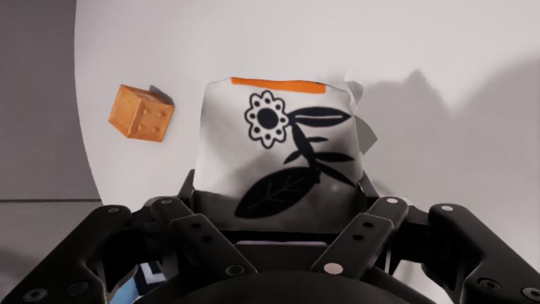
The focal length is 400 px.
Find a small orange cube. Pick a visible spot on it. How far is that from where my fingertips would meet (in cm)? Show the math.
Where the fingertips would meet: pixel (277, 181), depth: about 20.3 cm
Small orange cube: pixel (133, 108), depth: about 50.1 cm
Ahead = object depth - fingertip depth = 50.1 - 20.3 = 29.8 cm
Right of the fingertips: about -17.4 cm
Down from the fingertips: about -7.0 cm
Total distance = sqrt(ahead^2 + right^2 + down^2) = sqrt(29.8^2 + (-17.4)^2 + (-7.0)^2) = 35.2 cm
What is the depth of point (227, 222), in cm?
16.0
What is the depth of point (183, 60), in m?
0.529
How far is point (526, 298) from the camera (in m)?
0.098
